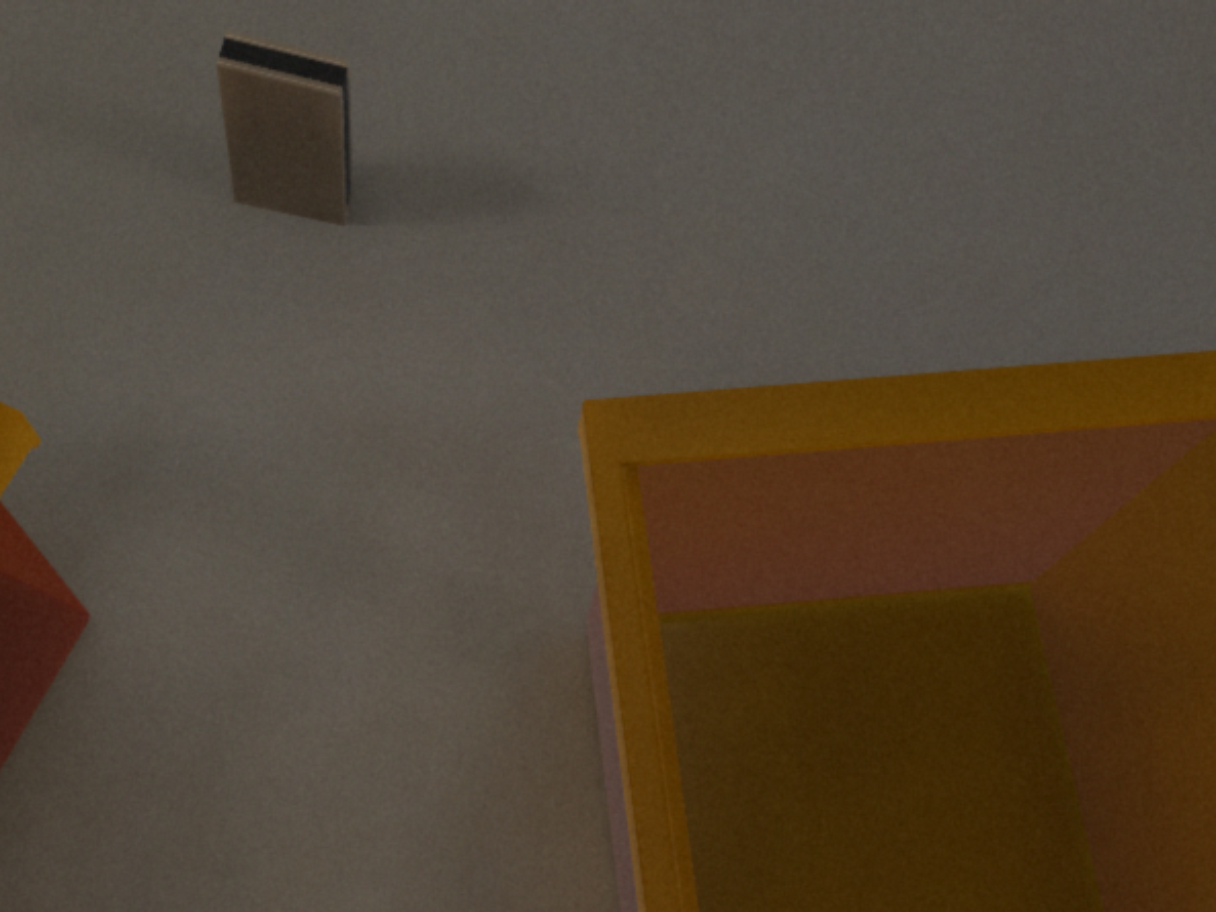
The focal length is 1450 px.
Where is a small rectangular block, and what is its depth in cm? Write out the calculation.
Location: (308, 91)
Edges: (225, 128), (350, 128)
Size in the image = 350 - 225 = 125 px
Physical size ≈ 3.8 cm
Distance = focal length × physical size / size in the image = 1450 × 3.8 / 125 = 44.1 cm
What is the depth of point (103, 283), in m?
0.450
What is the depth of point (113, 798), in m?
0.397
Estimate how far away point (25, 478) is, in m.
0.428
